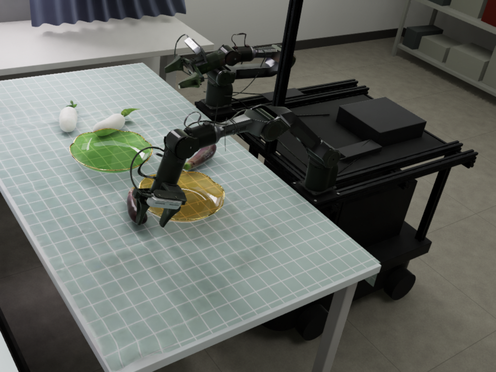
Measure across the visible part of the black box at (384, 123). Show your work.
Real span ~ 27.2 cm
Edge pixels: (349, 103), (410, 139)
Span in the image = sqrt((410 - 349)**2 + (139 - 103)**2) = 71 px
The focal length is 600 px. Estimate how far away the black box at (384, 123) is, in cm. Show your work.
Depth = focal length * real span / span in the image = 600 * 27.2 / 71 = 229.9 cm
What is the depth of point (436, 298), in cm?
264.6
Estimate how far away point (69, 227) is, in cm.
155.5
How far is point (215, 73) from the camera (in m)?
2.148
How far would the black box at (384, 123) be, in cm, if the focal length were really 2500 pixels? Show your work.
Depth = focal length * real span / span in the image = 2500 * 27.2 / 71 = 957.7 cm
